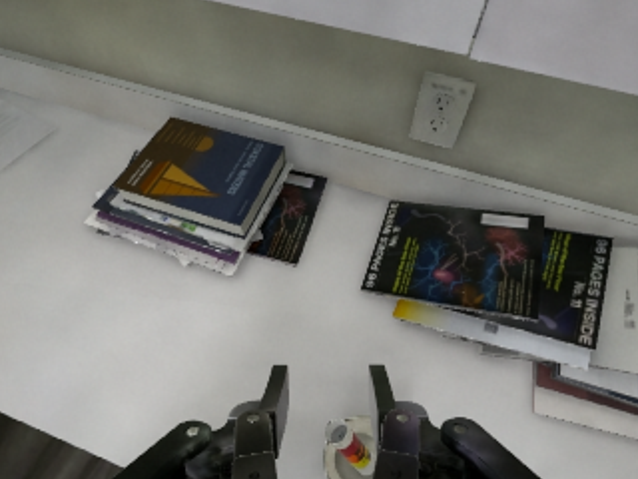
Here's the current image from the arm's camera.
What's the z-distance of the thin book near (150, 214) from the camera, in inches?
Approx. 26 in.
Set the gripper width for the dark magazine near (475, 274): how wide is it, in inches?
Approx. 11 in.
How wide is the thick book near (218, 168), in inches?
Approx. 10 in.
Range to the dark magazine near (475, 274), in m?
Approx. 0.59 m.
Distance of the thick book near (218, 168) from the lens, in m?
Approx. 0.66 m.
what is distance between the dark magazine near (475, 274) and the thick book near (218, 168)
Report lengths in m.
Approx. 0.48 m.
